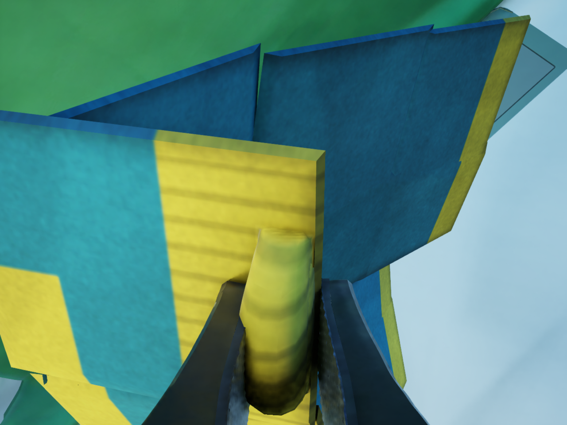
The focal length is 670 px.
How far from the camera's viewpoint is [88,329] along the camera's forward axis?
16.2 centimetres

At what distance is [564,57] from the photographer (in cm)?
62.9

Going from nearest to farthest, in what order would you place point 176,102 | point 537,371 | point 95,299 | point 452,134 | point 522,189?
point 95,299
point 176,102
point 452,134
point 537,371
point 522,189

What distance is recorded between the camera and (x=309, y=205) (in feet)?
0.408

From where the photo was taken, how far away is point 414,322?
1.958 feet

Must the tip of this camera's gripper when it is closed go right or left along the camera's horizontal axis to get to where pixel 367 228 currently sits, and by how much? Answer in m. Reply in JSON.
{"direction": "right", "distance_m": 0.038}

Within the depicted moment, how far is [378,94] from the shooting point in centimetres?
25.9

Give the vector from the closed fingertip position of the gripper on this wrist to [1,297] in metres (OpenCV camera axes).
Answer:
(-0.069, -0.001, 0.018)

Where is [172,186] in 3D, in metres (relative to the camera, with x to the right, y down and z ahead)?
(-0.021, -0.005, 0.130)

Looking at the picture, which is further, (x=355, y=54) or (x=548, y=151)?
(x=548, y=151)

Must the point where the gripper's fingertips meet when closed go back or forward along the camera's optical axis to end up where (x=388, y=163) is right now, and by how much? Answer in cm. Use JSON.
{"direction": "forward", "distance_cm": 14.4}

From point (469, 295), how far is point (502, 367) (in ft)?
0.218

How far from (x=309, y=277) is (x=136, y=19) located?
396 mm

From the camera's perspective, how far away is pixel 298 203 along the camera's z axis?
0.125 meters

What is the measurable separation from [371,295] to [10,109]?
0.918ft

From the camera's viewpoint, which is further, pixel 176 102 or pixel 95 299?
pixel 176 102

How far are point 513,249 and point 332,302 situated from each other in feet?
1.614

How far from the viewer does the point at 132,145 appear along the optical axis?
12.7cm

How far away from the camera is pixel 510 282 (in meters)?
0.575

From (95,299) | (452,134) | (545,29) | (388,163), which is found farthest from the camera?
(545,29)

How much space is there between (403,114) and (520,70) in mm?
415

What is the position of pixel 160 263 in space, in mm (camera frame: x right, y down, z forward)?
(-26, 11, 143)

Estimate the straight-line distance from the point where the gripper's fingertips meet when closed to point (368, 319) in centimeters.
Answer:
29.6

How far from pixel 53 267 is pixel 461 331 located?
48.1 centimetres

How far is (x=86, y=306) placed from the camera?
157mm

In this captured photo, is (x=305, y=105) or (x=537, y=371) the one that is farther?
(x=537, y=371)

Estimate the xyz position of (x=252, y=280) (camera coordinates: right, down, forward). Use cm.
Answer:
(-0.6, 1.3, 12.5)
